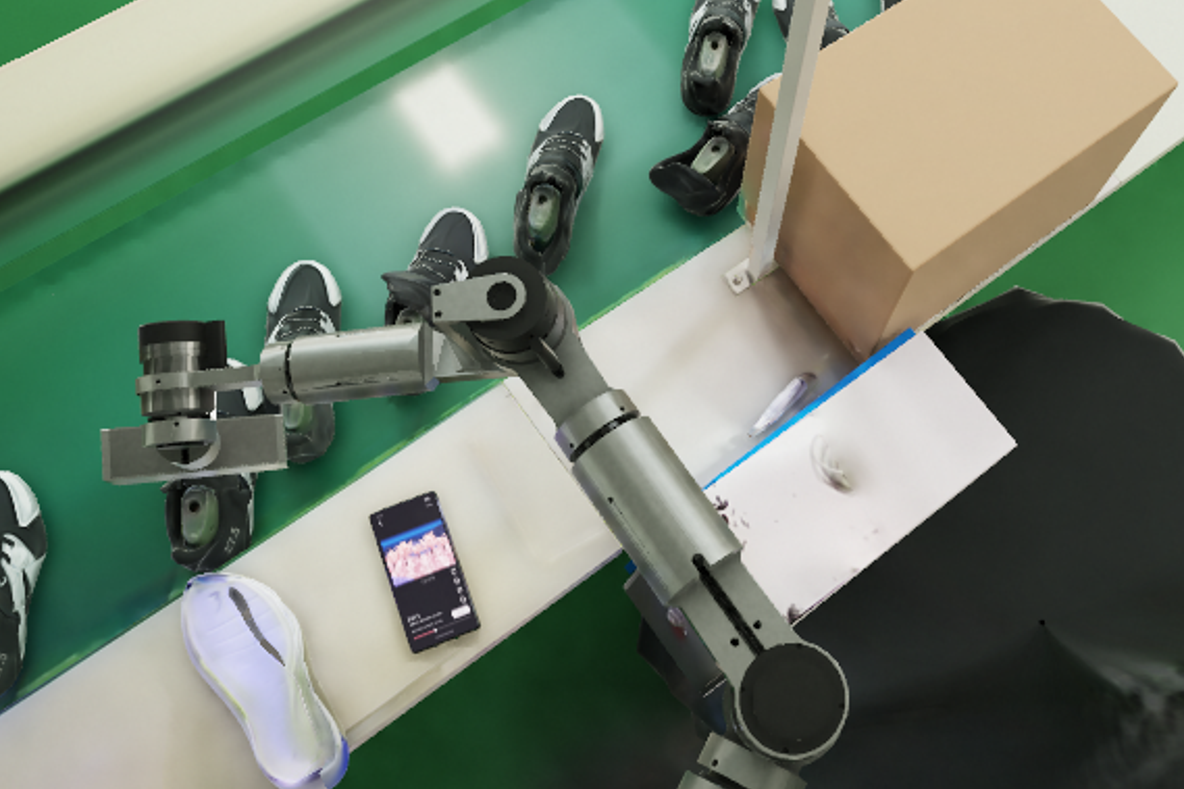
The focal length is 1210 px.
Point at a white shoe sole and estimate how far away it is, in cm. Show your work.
Position in the image: (300, 719)
Endpoints: (203, 574), (337, 784)
Apparent size = sqrt((337 - 203)^2 + (784 - 574)^2) = 249 px
Physical size: about 25.7 cm
Depth = focal length * physical size / apparent size = 1210 * 25.7 / 249 = 124.9 cm
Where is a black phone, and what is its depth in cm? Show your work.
Position in the image: (415, 590)
Endpoints: (400, 501), (447, 642)
Apparent size = sqrt((447 - 400)^2 + (642 - 501)^2) = 149 px
Physical size: about 16.0 cm
Depth = focal length * physical size / apparent size = 1210 * 16.0 / 149 = 129.9 cm
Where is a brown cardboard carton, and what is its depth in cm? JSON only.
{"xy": [908, 173], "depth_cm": 124.5}
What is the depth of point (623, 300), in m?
1.50
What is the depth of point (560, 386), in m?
0.85
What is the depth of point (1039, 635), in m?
1.76
